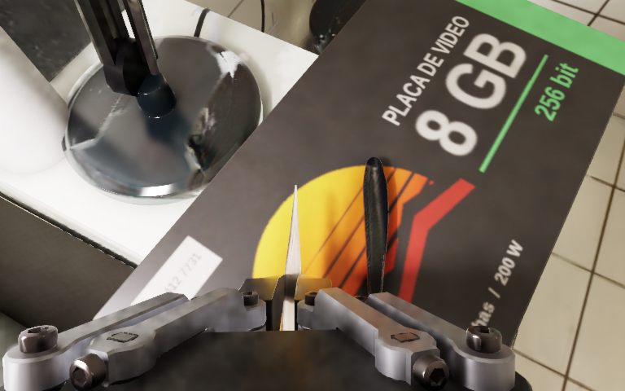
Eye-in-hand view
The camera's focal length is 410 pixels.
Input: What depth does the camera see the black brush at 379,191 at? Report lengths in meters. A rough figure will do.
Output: 0.22
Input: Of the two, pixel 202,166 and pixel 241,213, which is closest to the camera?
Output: pixel 241,213
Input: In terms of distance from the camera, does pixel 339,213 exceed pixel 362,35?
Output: No
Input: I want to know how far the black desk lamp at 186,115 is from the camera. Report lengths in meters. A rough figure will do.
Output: 0.32
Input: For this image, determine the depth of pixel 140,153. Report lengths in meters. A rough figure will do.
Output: 0.30
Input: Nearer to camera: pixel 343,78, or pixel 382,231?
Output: pixel 382,231
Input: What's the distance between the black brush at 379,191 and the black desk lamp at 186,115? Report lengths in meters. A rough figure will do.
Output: 0.18
